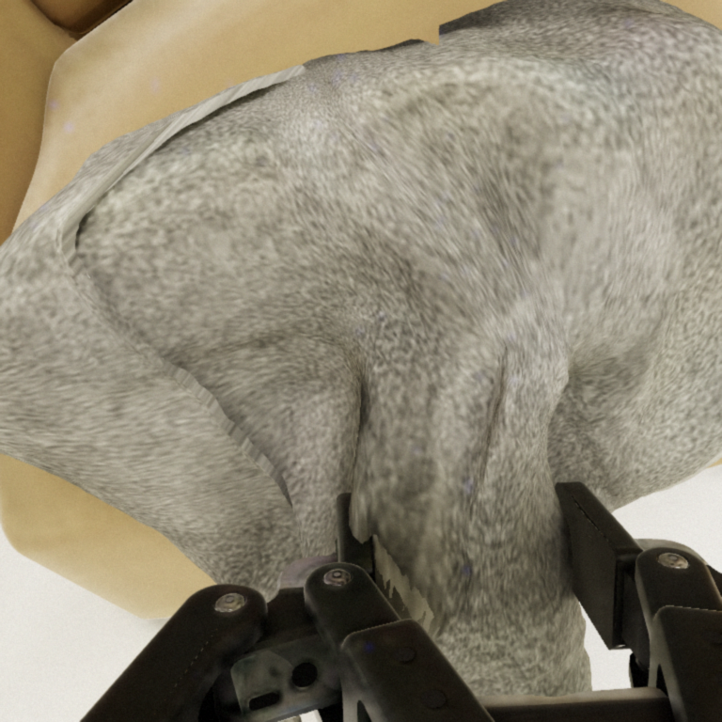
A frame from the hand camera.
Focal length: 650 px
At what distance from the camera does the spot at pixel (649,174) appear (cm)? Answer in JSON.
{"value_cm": 13.7}
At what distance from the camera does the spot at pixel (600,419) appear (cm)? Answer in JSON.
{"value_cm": 17.5}
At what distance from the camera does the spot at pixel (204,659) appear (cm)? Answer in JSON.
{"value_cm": 9.5}
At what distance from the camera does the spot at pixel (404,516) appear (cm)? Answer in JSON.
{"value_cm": 13.6}
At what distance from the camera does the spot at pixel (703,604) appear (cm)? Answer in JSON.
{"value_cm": 10.3}
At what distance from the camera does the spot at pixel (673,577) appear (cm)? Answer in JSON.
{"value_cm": 11.1}
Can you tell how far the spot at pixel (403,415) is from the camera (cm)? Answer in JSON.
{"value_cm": 14.1}
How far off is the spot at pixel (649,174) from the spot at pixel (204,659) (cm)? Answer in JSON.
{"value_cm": 12.5}
